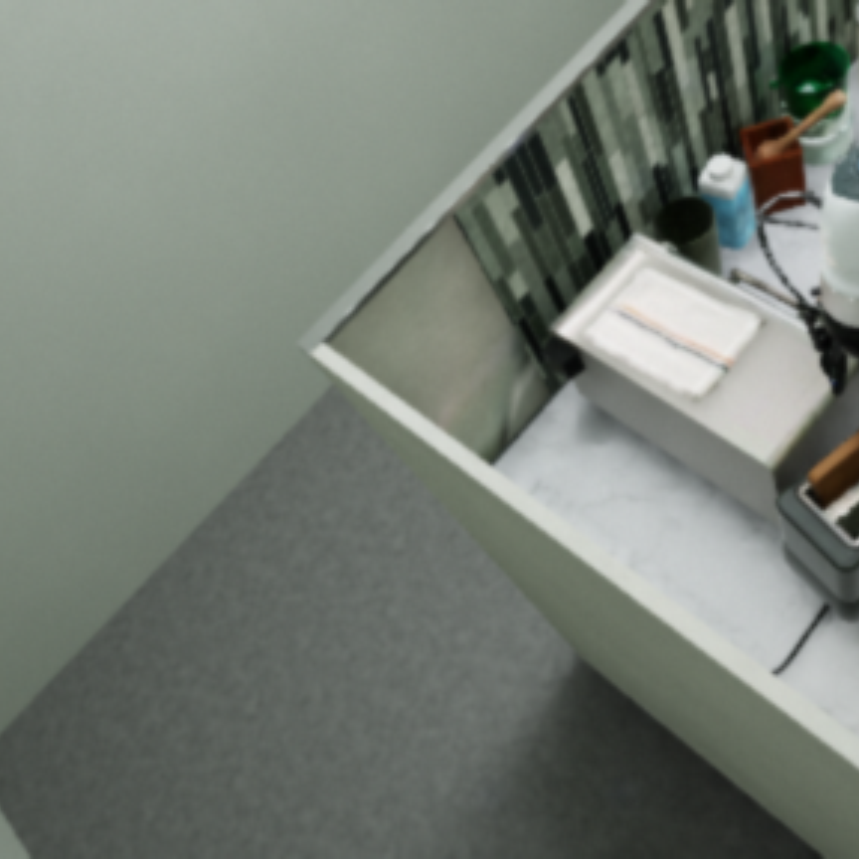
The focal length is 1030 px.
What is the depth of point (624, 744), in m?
2.220
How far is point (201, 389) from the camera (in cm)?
258.7
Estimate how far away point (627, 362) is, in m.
1.379
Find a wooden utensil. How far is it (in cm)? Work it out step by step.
Location: (776, 150)
Endpoints: (755, 160), (845, 95)
Span in pixels = sqrt((845 - 755)**2 + (160 - 95)**2) = 111 px
Actual span ~ 17.4 cm
Depth = focal length * actual span / span in pixels = 1030 * 17.4 / 111 = 161.5 cm
